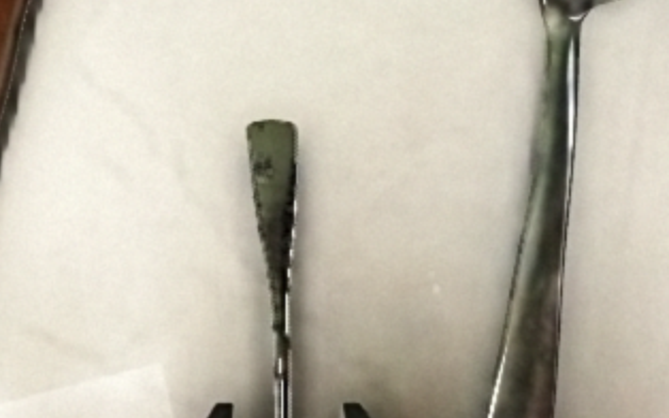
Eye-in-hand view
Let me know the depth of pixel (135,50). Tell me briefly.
The distance from the camera to pixel (135,50) is 18.8 cm.
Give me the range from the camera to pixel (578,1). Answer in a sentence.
The distance from the camera to pixel (578,1) comes out to 21.2 cm.
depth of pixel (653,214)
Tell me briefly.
Pixel (653,214) sits 19.9 cm from the camera.
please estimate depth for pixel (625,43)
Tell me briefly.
Measured from the camera, pixel (625,43) is 21.4 cm away.
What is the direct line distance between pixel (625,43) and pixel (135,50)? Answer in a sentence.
Pixel (135,50) lies at a distance from pixel (625,43) of about 15.4 cm.
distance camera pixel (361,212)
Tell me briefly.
The distance between the lens and pixel (361,212) is 18.4 cm.
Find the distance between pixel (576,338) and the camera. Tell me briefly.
Along the camera's viewing axis, pixel (576,338) is 18.3 cm out.
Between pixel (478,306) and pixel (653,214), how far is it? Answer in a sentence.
The direct distance between pixel (653,214) and pixel (478,306) works out to 6.2 cm.
